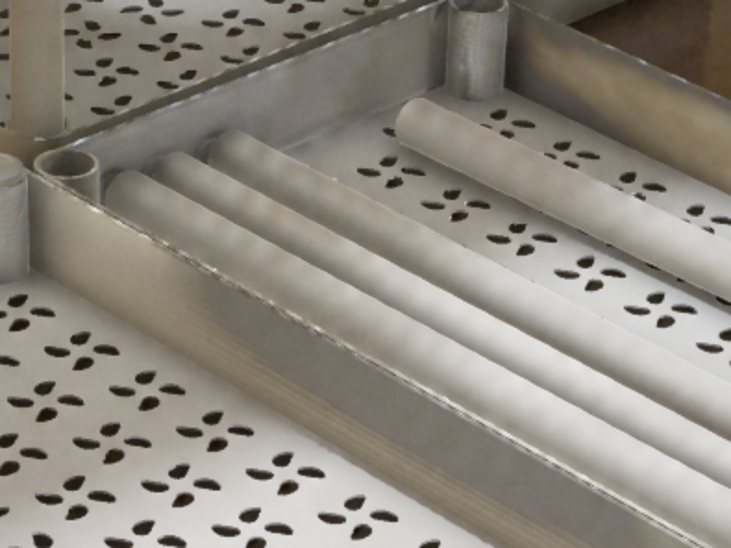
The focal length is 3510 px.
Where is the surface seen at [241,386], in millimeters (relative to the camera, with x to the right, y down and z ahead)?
(-35, 31, 984)

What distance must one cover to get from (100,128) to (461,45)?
139 mm

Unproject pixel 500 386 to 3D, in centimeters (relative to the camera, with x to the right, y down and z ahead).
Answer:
(3.7, 3.1, 96.3)

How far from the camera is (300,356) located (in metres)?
0.959

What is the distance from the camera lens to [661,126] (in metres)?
1.108

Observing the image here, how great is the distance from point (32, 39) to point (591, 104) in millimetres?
196

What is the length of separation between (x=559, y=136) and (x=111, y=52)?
0.155 meters

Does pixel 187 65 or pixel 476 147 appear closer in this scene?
pixel 476 147

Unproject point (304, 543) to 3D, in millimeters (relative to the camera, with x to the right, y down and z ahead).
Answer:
(-16, 71, 919)

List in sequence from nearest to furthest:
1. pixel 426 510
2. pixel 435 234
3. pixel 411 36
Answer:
pixel 426 510, pixel 435 234, pixel 411 36

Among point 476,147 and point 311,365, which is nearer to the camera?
point 311,365

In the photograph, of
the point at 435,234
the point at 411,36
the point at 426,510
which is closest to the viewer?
the point at 426,510

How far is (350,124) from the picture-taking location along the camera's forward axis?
44.45 inches

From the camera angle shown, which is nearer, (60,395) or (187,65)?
(60,395)

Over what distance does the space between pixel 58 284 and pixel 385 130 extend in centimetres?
14.4

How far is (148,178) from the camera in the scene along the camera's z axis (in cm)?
106.0

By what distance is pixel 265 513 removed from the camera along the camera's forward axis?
93.1 cm

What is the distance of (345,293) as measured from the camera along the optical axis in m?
1.003

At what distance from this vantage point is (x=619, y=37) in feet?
3.943

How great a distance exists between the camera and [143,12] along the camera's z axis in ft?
3.927

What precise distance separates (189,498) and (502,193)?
0.193 m

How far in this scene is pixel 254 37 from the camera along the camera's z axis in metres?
1.182

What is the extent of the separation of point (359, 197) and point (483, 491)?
6.24 inches
